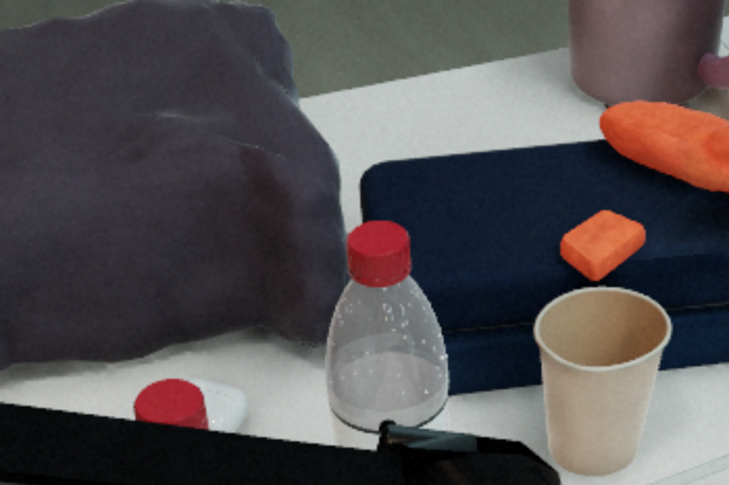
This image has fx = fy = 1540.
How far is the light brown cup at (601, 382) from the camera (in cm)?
92.1
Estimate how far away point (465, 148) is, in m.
1.209
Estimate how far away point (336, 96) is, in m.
1.283
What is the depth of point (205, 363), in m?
1.031
